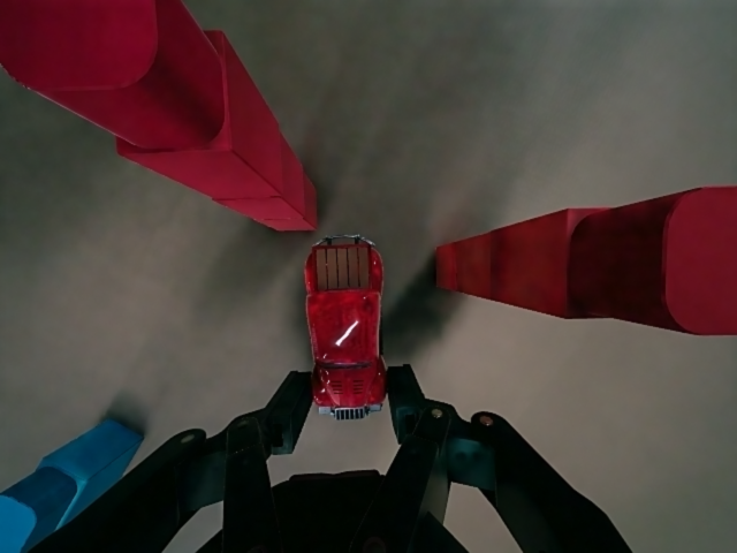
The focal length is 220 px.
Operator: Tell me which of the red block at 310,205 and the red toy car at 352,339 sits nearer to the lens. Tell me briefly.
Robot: Should be the red toy car.
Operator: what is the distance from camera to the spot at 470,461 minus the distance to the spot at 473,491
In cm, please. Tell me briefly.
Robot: Close to -10.1 cm.
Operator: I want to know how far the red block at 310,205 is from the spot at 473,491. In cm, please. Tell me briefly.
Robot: approx 26.6 cm
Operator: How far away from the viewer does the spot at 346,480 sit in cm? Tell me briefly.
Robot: 7.1 cm.
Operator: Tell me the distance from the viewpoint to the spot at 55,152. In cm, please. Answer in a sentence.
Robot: The camera is 17.2 cm from the spot at 55,152.
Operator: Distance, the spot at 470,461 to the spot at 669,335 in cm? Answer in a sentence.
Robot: It comes to 23.3 cm.
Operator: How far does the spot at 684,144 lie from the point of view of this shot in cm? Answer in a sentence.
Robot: It's roughly 17.8 cm from the lens.
